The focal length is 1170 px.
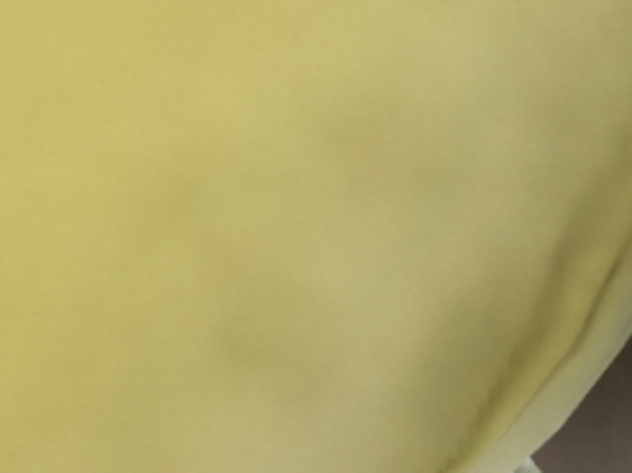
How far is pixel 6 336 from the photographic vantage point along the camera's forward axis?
46mm

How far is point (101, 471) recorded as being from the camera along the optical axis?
4.7 cm

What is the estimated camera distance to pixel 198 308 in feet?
0.156

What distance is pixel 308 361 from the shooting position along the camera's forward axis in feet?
0.156

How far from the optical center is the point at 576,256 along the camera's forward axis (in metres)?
0.054

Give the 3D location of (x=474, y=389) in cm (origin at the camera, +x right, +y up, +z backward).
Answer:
(0.6, -0.6, -5.1)

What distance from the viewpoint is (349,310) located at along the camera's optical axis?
48 millimetres

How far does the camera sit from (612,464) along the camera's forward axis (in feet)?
0.276

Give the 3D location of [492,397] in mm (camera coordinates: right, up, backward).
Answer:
(7, -7, -52)

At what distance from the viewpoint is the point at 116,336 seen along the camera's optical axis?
0.047 m

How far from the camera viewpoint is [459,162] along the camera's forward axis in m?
0.049

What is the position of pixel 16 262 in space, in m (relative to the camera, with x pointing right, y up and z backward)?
(-0.012, -0.001, -0.047)
